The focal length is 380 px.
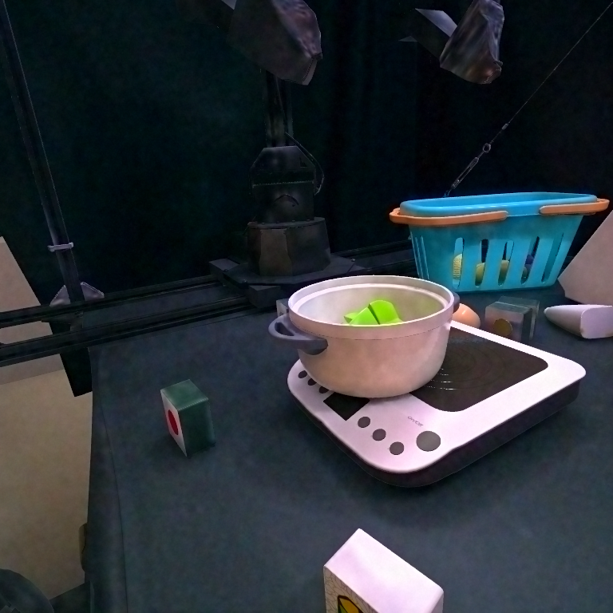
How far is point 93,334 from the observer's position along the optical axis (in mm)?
461

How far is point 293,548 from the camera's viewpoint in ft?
0.619

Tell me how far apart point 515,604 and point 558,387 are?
0.138 m

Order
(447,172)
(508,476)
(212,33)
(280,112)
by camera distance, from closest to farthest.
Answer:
1. (508,476)
2. (280,112)
3. (212,33)
4. (447,172)

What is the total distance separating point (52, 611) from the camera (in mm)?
153

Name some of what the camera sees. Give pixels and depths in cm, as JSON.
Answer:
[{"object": "cream container", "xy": [322, 337], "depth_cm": 23.3}, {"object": "green sushi slice", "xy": [189, 429], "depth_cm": 25.3}, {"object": "teal basket", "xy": [513, 219], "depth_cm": 48.9}]

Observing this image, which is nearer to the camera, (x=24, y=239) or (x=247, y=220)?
(x=24, y=239)

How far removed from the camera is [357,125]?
2.532 feet

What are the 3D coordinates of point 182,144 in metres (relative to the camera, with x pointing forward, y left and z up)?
(0.654, 0.216, 0.283)

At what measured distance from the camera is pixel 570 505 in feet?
0.660

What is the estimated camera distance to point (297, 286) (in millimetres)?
521

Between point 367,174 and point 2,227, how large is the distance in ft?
2.156

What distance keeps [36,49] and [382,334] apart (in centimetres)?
62.7

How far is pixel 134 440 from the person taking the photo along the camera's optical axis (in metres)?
0.279

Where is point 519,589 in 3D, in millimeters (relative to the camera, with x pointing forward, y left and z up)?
(163, -92, -123)

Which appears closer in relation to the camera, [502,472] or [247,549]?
[247,549]

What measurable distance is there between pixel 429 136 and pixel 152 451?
0.843m

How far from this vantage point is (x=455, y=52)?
14.9cm
